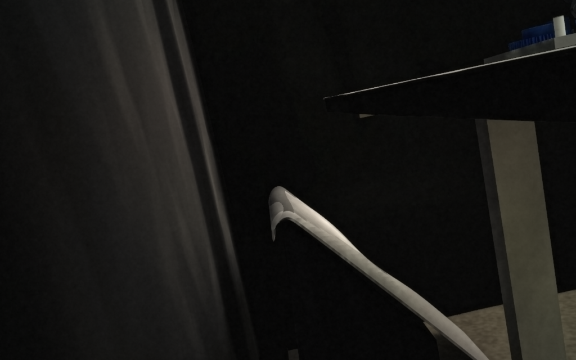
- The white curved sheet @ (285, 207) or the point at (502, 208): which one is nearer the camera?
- the point at (502, 208)
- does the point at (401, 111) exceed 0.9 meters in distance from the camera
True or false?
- false
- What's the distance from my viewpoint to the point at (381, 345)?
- around 1.170 meters
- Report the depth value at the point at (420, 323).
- around 1.211 meters
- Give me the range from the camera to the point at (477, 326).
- around 1.561 meters
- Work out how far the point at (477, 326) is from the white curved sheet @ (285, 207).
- around 0.779 meters
